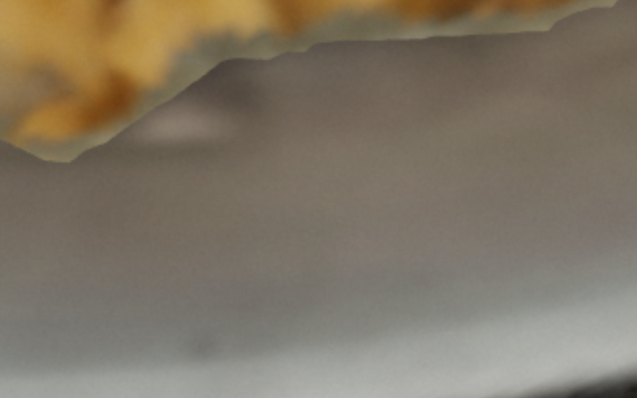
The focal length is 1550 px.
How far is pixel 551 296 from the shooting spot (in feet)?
0.459

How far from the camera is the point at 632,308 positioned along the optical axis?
139mm

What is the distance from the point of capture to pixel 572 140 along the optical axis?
0.166 m

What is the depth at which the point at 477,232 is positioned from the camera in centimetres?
15.1

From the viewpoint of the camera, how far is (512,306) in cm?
14.0

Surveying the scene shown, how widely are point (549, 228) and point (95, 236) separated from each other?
1.78 inches

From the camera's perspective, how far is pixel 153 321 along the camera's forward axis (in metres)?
0.140

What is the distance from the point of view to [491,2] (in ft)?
0.645

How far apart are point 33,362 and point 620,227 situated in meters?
0.056

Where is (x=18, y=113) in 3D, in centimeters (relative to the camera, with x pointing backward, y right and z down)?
(-17.9, -3.5, -1.0)

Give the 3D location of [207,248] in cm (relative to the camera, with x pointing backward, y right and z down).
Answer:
(-15.3, -1.1, 0.5)

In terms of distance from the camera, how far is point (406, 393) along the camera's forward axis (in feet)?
0.446

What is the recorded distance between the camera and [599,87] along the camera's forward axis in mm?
176

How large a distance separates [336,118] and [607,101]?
3.1 cm

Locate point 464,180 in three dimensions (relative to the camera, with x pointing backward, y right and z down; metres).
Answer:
(-0.162, 0.015, -0.002)
